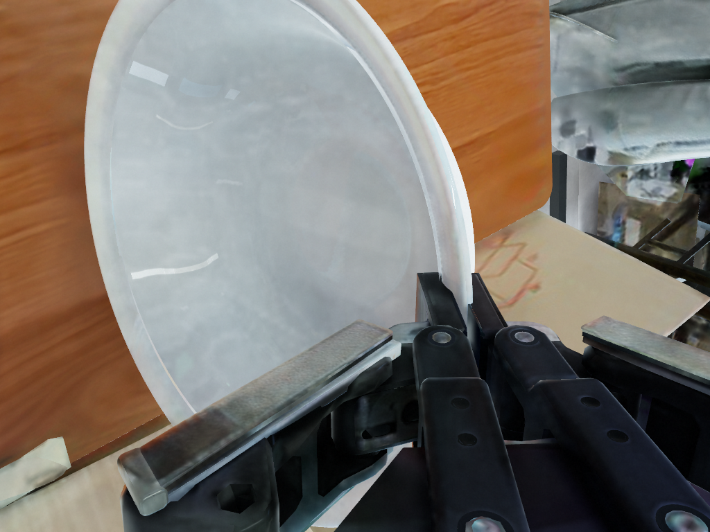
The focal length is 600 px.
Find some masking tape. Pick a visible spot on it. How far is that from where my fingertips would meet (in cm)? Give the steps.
Where the fingertips would meet: pixel (445, 302), depth ≈ 17.3 cm
Masking tape: pixel (26, 467), depth ≈ 36.3 cm
Forward = object depth − fingertip depth = 36.3 − 17.3 = 19.0 cm
Right of the fingertips ≈ -22.6 cm
Down from the fingertips ≈ 11.2 cm
Straight-line distance = √(forward² + right² + down²) = √(19.0² + (-22.6)² + 11.2²) = 31.6 cm
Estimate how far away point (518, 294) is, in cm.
51.0
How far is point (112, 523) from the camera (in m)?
0.360
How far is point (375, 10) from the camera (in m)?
0.408
